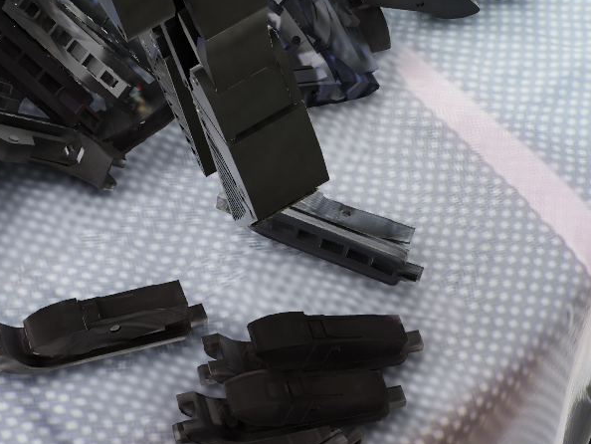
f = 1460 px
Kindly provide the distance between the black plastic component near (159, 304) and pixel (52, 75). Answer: Roughly 10.0 centimeters in a straight line.
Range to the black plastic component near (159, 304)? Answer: It's about 48.0 centimeters away.
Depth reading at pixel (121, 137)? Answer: Somewhere near 54.0 centimeters.
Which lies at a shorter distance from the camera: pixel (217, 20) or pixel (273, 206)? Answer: Pixel (217, 20) is nearer the lens.
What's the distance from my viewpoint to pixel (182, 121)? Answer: Estimated at 47.1 centimeters.
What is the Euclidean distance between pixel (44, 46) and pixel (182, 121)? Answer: My estimate is 8.7 centimeters.
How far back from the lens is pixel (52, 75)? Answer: Estimated at 52.2 centimeters.
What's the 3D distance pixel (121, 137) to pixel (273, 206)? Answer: I get 13.3 centimeters.
